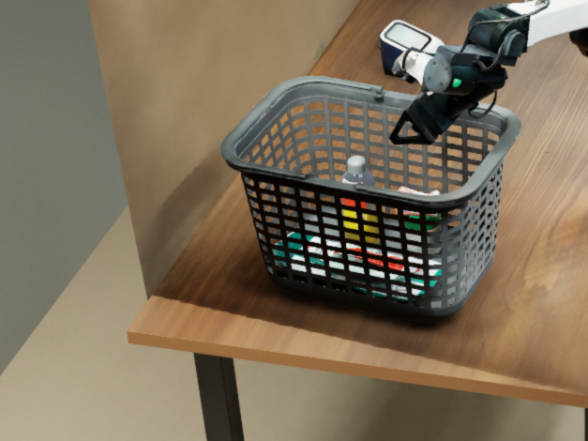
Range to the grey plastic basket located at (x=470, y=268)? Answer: 2.93 m
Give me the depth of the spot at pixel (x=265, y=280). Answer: 3.11 m
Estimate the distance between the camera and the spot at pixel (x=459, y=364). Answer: 2.87 m
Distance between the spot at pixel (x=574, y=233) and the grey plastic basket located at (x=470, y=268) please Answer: 0.30 m
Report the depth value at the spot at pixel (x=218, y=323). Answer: 3.02 m
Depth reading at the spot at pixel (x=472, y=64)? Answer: 2.76 m
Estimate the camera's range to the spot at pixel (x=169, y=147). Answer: 3.11 m
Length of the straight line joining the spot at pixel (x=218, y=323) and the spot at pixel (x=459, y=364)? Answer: 0.42 m
